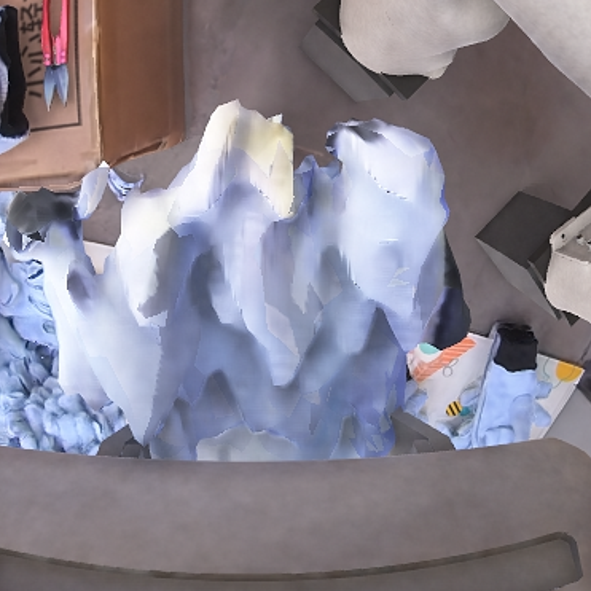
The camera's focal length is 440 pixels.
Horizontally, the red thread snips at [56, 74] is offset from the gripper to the left.
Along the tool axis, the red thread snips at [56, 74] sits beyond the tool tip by 18.3 cm.
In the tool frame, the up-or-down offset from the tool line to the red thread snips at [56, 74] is 15.0 cm up.
